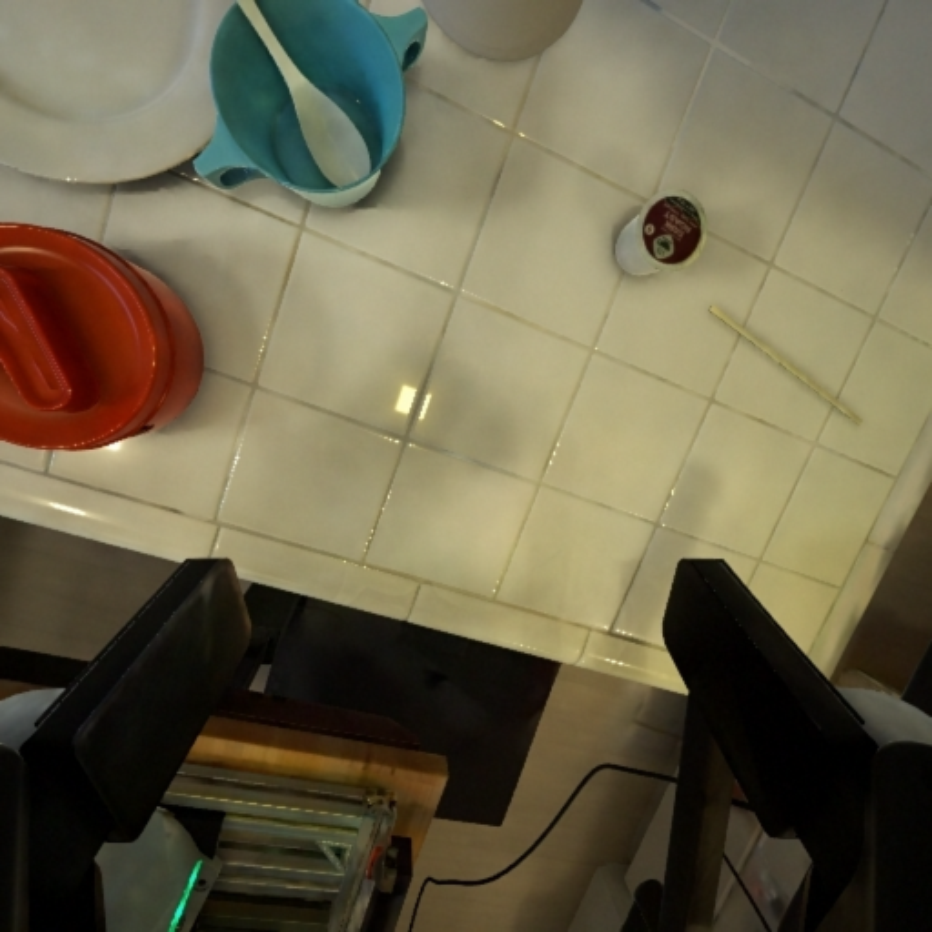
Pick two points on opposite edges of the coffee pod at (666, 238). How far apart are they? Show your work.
Real span ≈ 4.9 cm
Edge pixels: (637, 215), (693, 261)
Apparent span = sqrt((693 - 637)^2 + (261 - 215)^2) = 72 px
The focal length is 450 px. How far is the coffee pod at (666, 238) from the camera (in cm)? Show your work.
Distance from the camera = focal length * real span / apparent span = 450 * 4.9 / 72 = 30.6 cm
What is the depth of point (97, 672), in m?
0.06
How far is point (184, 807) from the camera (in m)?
0.46
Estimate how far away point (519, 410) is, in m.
0.35
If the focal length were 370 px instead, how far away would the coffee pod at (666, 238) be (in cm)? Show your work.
Distance from the camera = focal length * real span / apparent span = 370 * 4.9 / 72 = 25.2 cm
